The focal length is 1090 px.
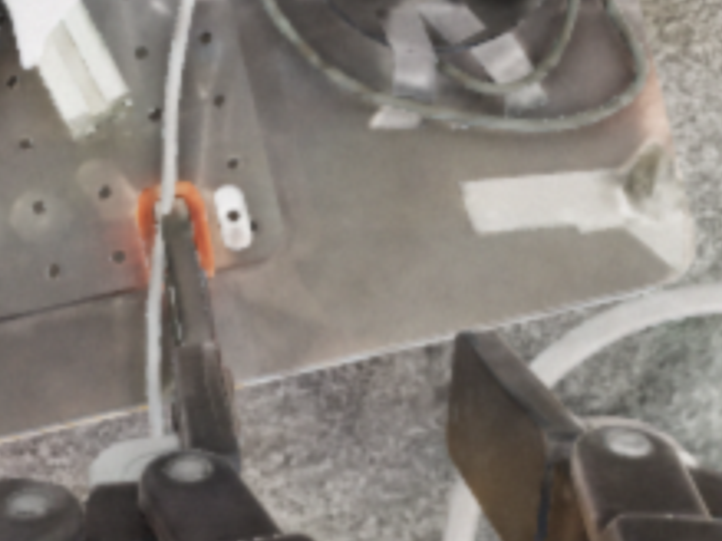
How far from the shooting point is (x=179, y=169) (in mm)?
413

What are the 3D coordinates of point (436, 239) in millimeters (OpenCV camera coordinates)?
(28, -12, 437)

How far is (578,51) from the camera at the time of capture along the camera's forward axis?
46.0cm

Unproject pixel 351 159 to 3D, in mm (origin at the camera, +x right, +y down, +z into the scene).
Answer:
(-5, -43, 437)

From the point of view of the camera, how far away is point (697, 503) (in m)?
0.12

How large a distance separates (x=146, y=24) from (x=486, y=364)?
29.9cm

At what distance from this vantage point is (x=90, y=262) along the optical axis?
0.40 metres

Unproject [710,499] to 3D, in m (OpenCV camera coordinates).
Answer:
(0.040, 0.027, 0.135)

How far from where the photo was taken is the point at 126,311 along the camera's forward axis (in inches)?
16.25

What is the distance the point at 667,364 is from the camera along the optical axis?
1244mm

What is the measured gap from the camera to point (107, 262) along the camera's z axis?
402 millimetres

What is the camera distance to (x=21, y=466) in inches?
43.37

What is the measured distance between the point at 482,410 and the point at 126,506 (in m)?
0.06

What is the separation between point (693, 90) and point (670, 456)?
4.052ft

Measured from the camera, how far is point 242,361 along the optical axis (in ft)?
1.37
